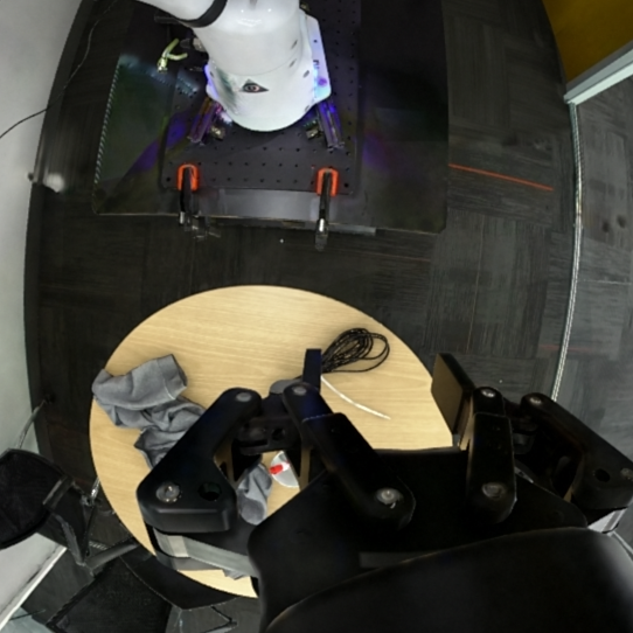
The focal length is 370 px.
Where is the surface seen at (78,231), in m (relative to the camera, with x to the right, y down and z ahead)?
(-1.125, -0.393, 1.442)

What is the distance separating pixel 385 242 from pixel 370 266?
12.0cm

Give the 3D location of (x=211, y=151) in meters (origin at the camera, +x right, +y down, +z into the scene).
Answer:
(-0.161, -0.255, 0.509)

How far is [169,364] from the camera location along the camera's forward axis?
74.6 centimetres

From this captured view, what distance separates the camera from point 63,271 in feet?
4.817

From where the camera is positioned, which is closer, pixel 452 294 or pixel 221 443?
pixel 221 443

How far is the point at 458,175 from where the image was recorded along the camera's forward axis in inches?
55.93

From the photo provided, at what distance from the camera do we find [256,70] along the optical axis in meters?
0.326

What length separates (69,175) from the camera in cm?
140.0

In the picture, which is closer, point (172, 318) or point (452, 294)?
point (172, 318)

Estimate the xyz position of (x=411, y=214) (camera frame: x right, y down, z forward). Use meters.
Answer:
(0.148, -0.156, 0.536)

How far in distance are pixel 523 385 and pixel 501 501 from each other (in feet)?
5.919

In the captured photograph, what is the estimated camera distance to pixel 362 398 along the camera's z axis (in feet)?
2.541

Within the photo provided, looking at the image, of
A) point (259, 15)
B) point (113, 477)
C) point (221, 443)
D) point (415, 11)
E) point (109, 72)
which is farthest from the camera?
point (109, 72)

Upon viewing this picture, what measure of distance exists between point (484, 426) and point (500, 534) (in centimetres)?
3.6

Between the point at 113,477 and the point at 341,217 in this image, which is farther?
the point at 113,477

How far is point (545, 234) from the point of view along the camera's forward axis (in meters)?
1.456

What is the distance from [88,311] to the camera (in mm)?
1497

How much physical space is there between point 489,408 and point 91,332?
1.798 meters

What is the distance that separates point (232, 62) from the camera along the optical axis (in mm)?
306

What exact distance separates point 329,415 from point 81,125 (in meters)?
1.967

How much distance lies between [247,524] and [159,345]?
2.469 feet

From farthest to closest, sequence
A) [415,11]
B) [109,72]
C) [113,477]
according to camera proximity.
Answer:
1. [109,72]
2. [113,477]
3. [415,11]
